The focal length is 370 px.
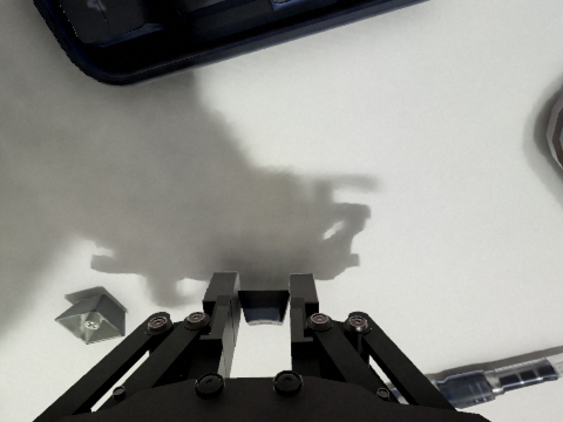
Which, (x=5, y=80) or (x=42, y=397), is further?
(x=42, y=397)

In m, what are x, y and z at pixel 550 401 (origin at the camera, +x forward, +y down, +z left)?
(0.201, 0.105, -0.148)

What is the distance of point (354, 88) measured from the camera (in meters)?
0.090

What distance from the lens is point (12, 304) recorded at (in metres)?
0.145

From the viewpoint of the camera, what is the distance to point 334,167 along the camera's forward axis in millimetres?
104

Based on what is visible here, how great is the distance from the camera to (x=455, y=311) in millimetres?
148

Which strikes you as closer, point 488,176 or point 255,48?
point 255,48

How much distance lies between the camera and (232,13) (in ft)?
0.253

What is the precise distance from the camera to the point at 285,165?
0.104 meters

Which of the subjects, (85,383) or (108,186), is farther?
(108,186)

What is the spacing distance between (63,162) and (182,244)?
4.3 centimetres

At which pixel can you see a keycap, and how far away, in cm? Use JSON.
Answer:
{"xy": [257, 313], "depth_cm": 12.1}

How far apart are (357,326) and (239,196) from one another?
50 millimetres

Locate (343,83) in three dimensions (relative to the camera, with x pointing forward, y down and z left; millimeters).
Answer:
(89, -31, -15)

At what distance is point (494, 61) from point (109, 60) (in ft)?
0.288

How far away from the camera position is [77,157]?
4.02 inches

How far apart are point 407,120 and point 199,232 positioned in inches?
2.81

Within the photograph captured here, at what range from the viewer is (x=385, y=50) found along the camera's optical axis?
8.4 cm
